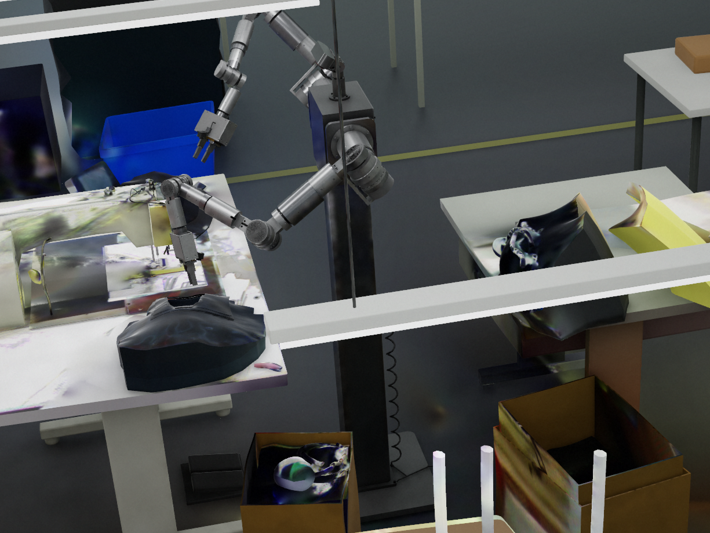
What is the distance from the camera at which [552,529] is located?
4547mm

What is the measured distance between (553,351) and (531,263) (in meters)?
0.51

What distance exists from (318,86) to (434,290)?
2.29 metres

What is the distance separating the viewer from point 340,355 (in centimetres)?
494.7

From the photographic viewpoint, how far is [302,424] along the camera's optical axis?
5.69 meters

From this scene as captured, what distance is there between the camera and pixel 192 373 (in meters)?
4.15

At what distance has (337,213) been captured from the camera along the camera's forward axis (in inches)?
184.63

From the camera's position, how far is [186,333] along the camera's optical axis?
414.9 cm

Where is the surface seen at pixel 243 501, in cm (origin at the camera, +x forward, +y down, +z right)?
(431.1, 73.3, -34.9)

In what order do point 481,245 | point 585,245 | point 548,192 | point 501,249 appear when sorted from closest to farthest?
point 585,245, point 501,249, point 481,245, point 548,192

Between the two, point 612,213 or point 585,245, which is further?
point 612,213

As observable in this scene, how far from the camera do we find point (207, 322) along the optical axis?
4.25 meters

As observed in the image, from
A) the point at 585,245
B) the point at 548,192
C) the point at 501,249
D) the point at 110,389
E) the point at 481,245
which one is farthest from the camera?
the point at 548,192

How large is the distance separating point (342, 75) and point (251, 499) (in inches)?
55.17

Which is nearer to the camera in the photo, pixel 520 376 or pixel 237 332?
pixel 237 332

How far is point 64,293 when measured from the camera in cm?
473.8

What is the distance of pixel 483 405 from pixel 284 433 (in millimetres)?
1334

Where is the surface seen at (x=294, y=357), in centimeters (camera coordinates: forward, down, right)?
(615.1, 40.5, -27.1)

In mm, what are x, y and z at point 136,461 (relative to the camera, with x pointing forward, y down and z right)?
(4764, 672, -754)

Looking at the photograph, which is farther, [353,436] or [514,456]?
[353,436]

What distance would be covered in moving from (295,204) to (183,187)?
36.2cm

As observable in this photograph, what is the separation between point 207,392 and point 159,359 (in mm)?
185

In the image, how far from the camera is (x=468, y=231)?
207.52 inches
